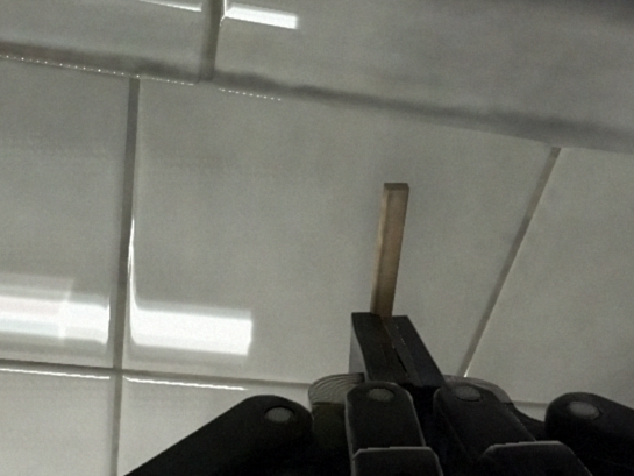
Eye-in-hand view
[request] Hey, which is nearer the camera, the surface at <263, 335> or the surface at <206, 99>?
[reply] the surface at <206, 99>
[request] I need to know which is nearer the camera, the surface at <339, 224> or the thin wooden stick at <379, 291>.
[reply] the thin wooden stick at <379, 291>
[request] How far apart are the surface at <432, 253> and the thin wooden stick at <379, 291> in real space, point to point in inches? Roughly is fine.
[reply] 2 in
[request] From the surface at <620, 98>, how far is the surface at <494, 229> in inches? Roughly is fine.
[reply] 2 in
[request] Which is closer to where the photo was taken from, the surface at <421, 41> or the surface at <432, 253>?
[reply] the surface at <421, 41>
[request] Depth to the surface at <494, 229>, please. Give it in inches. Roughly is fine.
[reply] 8 in
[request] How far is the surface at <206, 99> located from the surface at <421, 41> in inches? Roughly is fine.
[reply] 2 in
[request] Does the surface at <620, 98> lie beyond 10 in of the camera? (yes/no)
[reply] no
